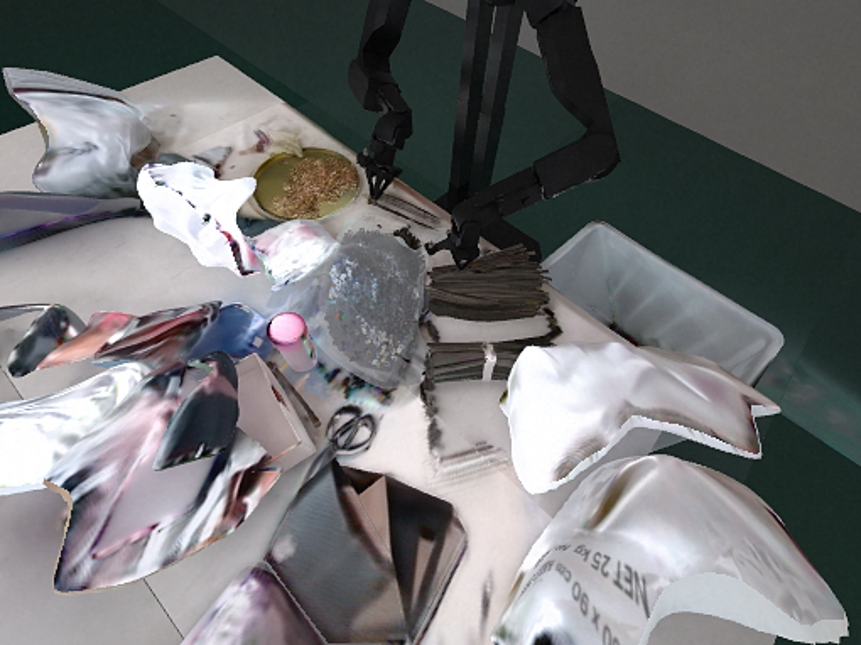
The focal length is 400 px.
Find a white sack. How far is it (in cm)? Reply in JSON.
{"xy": [650, 524], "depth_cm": 62.6}
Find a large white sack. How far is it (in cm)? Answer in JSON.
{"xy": [608, 382], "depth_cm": 82.6}
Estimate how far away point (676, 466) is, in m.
0.671
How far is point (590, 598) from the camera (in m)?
0.589
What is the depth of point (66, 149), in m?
1.082
